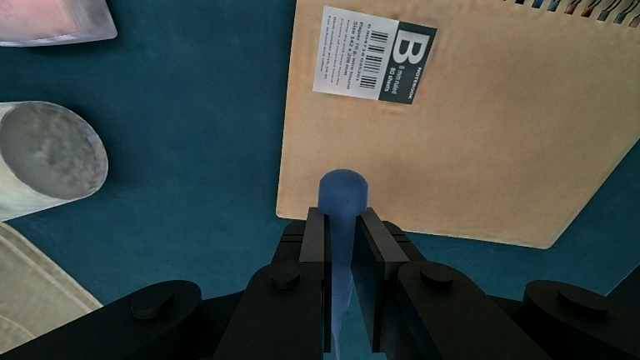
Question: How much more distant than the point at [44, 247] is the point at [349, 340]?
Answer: by 2.4 in

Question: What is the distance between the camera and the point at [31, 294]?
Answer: The camera is 7.5 in from the point at [31, 294].

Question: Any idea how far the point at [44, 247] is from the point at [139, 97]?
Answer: I'd say 6.5 in.

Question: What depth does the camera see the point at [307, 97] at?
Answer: It's 5.2 in away.

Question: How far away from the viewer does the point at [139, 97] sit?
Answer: That's 5.4 in.

